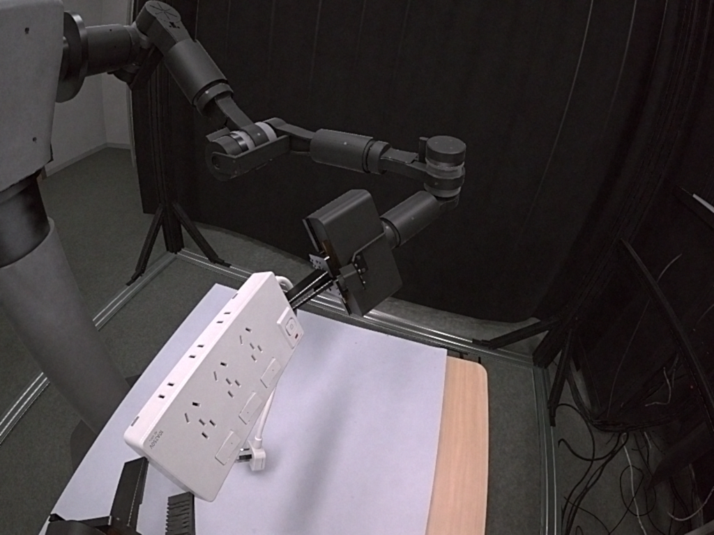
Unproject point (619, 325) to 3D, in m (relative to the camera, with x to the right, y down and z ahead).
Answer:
(1.155, 0.256, 1.133)

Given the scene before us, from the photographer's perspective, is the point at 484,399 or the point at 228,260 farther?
the point at 228,260

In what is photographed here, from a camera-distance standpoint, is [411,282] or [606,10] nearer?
[606,10]

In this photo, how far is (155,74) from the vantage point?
3.651 ft

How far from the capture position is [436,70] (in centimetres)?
101.9

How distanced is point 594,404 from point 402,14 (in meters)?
1.777

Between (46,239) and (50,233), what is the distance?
0.018 metres

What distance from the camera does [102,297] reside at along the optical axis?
134.2 cm

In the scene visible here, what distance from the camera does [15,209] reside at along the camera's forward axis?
12.26 inches

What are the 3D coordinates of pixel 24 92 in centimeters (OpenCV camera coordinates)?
(-45.9, -24.1, 24.7)

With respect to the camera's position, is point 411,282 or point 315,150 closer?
point 315,150

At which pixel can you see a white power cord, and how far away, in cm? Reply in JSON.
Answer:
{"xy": [256, 462], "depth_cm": 36.7}

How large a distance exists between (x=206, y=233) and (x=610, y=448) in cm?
250.6

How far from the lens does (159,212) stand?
4.973 feet

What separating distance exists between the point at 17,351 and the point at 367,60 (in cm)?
201.6

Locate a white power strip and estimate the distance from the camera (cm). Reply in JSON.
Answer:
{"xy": [219, 392], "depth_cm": 24.1}

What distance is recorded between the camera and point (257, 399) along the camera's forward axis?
0.277 metres

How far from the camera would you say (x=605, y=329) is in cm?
123.1

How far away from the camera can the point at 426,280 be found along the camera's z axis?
5.054 feet
